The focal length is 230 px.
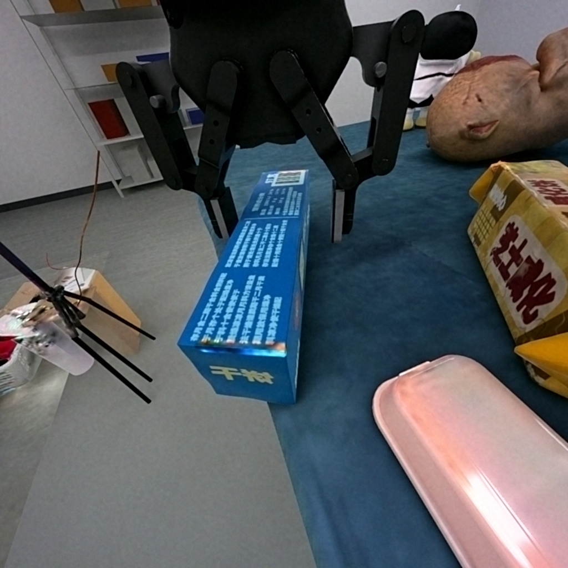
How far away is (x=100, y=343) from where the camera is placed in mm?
768

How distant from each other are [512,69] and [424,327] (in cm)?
34.3

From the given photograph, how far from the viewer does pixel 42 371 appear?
103.2cm

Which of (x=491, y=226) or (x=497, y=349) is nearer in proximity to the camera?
(x=497, y=349)

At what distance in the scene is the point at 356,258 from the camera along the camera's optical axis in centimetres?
20.4

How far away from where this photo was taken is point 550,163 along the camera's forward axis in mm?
162

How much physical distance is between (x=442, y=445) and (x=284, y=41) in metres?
0.170

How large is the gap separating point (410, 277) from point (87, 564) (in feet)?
3.364

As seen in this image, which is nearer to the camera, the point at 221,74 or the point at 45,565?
the point at 221,74

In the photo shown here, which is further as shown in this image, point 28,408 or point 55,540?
point 28,408

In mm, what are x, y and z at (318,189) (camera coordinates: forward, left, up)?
(325, -48, 133)

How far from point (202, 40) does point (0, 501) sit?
1.280 meters

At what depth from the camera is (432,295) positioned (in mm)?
164

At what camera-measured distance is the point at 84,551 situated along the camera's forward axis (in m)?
0.610

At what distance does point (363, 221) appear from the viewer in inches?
9.79

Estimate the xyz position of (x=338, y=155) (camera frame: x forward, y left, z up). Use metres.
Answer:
(0.123, -0.029, 0.068)

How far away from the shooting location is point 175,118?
0.448 ft

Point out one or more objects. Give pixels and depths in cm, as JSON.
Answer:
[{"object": "brown plush toy", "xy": [501, 89], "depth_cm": 26.8}, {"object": "blue biscuit box", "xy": [267, 259], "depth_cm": 12.8}]
